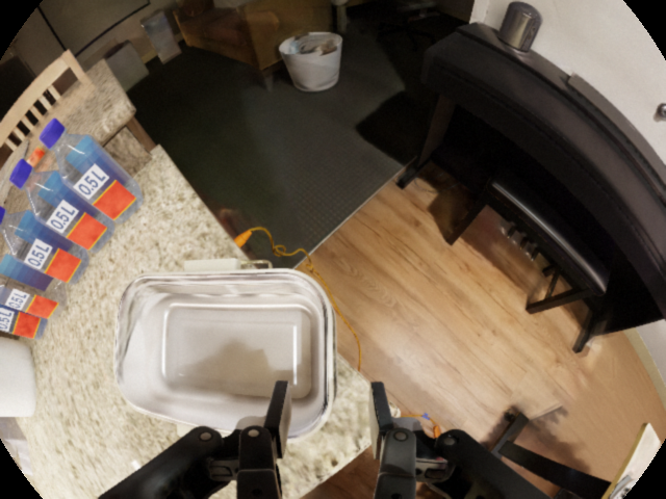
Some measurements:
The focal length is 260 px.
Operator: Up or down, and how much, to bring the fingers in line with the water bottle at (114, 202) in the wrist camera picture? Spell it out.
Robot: up one hundred twenty-five millimetres
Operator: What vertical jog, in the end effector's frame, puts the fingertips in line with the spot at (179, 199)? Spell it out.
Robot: up one hundred twenty-four millimetres
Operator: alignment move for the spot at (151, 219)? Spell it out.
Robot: left two hundred thirty-eight millimetres; up ninety-nine millimetres
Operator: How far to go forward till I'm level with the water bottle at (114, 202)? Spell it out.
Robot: one hundred forty-five millimetres
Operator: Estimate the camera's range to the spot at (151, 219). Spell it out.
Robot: two hundred ninety-one millimetres
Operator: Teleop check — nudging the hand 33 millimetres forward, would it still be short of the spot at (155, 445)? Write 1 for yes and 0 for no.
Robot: 1
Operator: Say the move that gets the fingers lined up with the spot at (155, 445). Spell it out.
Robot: left one hundred ninety-four millimetres; down one hundred forty-five millimetres
